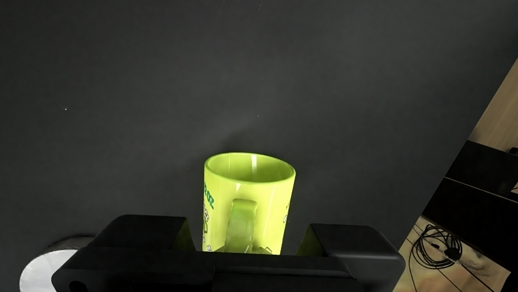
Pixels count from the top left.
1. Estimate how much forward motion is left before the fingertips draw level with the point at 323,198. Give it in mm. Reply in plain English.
Roughly 89 mm ahead of the tips.
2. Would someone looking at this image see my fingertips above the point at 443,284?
Yes.
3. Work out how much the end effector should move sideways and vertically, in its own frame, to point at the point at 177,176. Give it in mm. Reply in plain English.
To center the point at 177,176 on the tool axis, the gripper moves 83 mm left and 26 mm up.
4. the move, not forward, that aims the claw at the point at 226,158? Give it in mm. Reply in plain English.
You'd go 21 mm left and 52 mm up.
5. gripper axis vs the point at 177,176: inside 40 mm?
no
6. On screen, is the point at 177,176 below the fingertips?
No.
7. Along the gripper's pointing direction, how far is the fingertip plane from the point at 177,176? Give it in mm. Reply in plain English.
It's 82 mm.
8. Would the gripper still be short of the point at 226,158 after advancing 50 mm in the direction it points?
yes
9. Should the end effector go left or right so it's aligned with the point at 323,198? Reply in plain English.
Right, I think.
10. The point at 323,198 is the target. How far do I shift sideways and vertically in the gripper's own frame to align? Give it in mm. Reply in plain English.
It's 104 mm right and 10 mm down in the gripper's frame.
